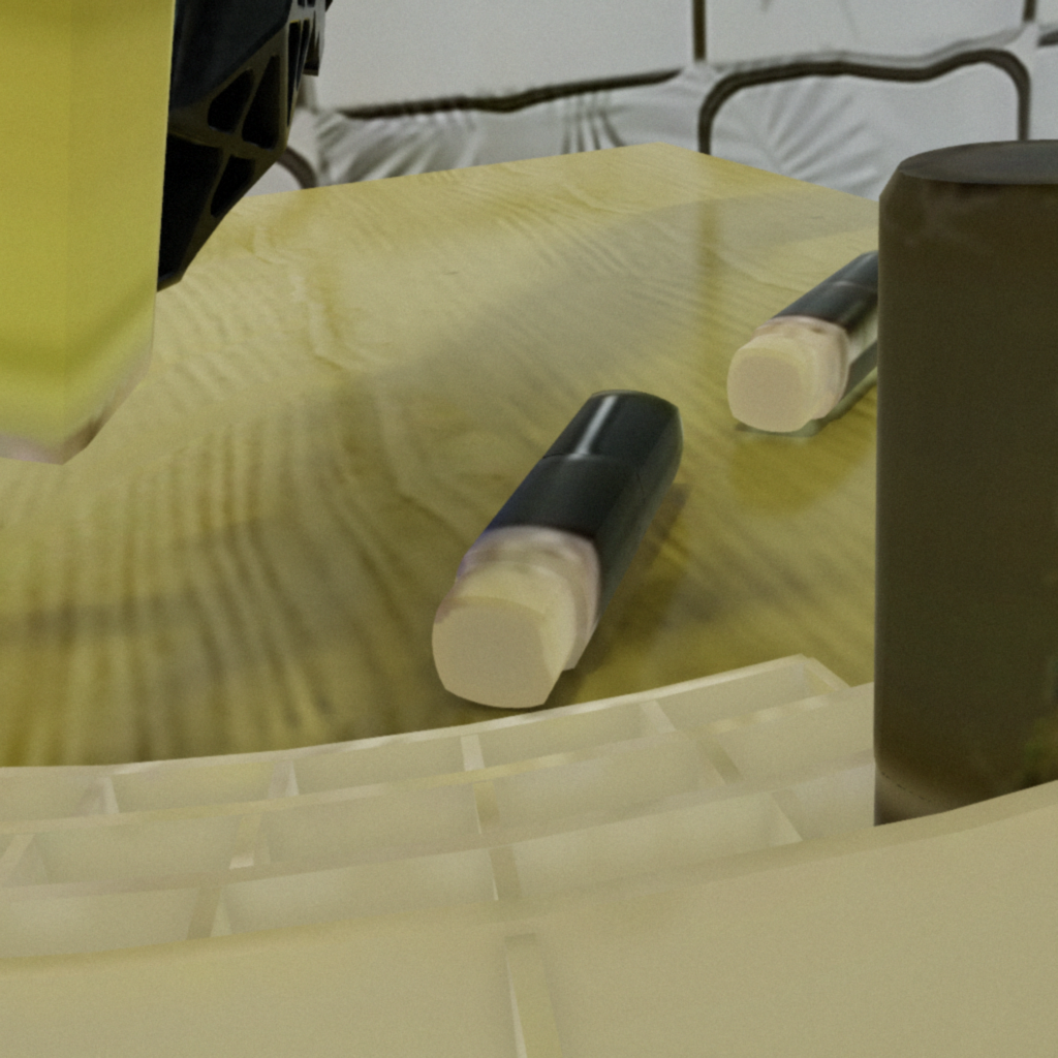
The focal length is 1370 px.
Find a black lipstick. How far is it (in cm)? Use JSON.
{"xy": [556, 556], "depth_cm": 19.7}
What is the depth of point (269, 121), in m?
0.147
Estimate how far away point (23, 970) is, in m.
0.087
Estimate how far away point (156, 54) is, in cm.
8.6
